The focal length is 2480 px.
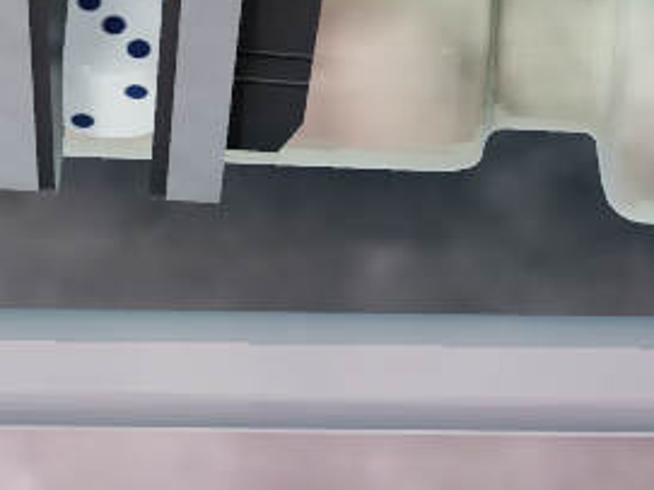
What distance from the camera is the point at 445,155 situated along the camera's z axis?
266 millimetres

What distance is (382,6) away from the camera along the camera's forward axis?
0.258 meters

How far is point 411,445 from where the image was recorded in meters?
0.267

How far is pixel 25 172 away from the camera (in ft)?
0.744

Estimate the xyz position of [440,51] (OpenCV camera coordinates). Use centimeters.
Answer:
(1.2, -2.0, 25.8)

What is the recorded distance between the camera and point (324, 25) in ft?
0.847

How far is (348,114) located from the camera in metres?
0.261

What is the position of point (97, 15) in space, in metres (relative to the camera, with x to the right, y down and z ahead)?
(-0.022, -0.022, 0.232)

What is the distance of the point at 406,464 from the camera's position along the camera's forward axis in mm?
266

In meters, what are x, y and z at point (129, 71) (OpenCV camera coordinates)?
(-0.018, -0.016, 0.229)

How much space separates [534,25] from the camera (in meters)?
0.263

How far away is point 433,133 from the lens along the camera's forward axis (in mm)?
263
